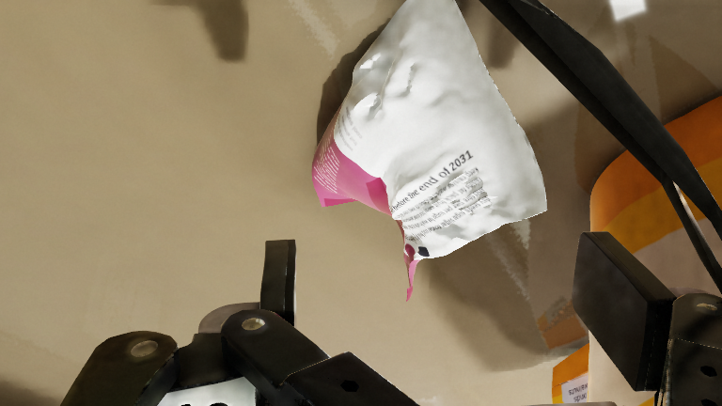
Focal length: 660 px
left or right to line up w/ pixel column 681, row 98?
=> right
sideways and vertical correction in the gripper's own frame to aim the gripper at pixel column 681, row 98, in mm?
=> right by 95 millimetres / up by 29 millimetres
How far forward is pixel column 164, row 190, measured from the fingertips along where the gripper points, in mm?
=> 94 millimetres
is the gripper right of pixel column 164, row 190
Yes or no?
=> yes
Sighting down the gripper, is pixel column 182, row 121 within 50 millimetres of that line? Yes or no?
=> no
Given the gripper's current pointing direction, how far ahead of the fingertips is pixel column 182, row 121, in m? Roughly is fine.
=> 0.07 metres
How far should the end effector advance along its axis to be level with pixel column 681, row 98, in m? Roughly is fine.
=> 0.06 metres
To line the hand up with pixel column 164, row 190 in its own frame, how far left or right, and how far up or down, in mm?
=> left by 87 millimetres / down by 12 millimetres
